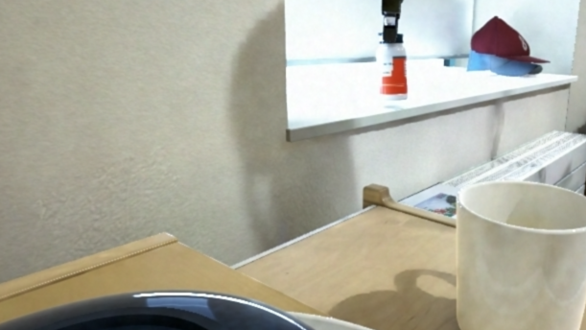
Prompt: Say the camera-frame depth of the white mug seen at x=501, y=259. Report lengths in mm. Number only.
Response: 255

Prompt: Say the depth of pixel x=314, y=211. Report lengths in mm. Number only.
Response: 675

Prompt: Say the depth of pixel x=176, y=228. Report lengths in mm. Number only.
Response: 537

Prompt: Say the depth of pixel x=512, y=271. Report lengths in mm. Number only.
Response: 253

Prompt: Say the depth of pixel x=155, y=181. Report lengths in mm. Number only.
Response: 512

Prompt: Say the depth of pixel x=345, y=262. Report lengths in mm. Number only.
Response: 430

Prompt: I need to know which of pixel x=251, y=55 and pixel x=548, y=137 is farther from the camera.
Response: pixel x=548, y=137

